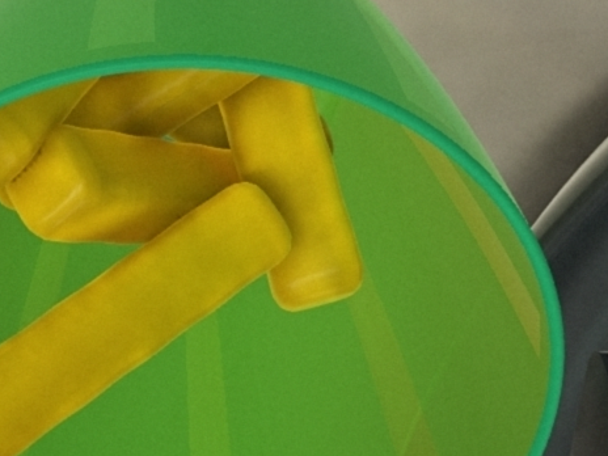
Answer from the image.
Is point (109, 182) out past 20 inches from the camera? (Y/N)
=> N.
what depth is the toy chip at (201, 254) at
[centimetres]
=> 18 centimetres, roughly.
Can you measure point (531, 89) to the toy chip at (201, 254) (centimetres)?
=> I get 7 centimetres.
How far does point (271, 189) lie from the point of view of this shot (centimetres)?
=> Roughly 19 centimetres from the viewpoint.
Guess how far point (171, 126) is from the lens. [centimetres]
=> Around 20 centimetres.
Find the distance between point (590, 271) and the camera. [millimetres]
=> Around 237 millimetres.
